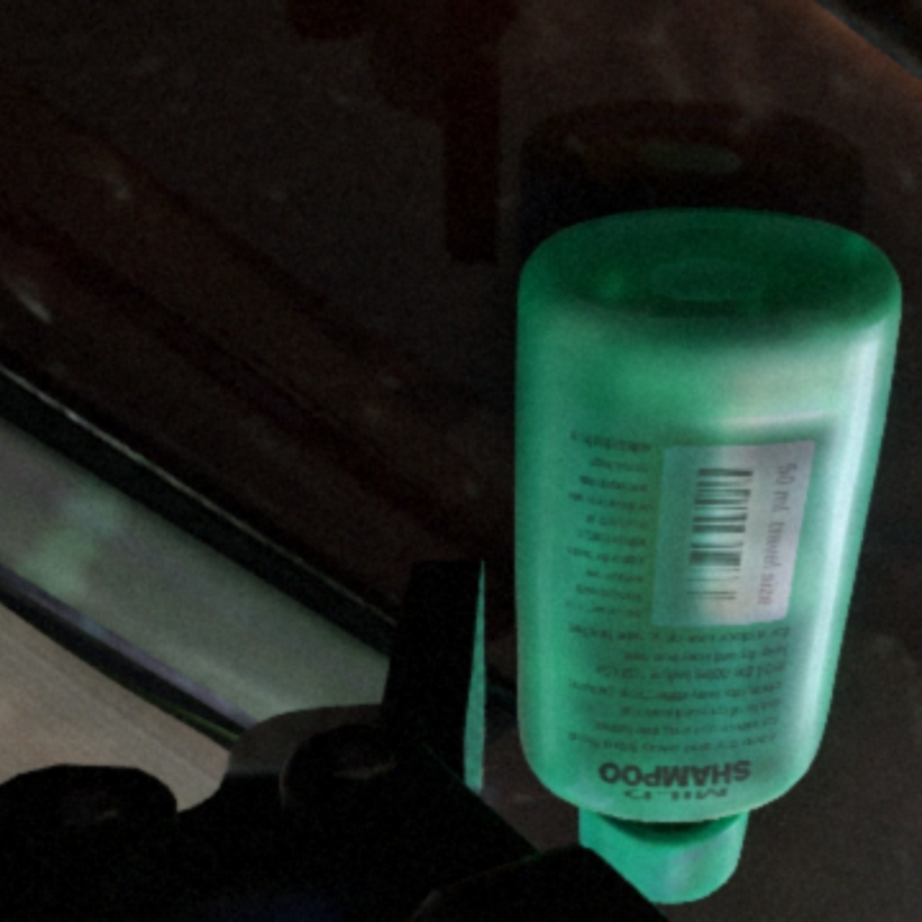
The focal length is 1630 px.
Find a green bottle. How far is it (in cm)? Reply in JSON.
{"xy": [631, 587], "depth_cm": 18.2}
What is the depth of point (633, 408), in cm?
16.4
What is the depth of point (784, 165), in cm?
17.3
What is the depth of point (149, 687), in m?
0.182
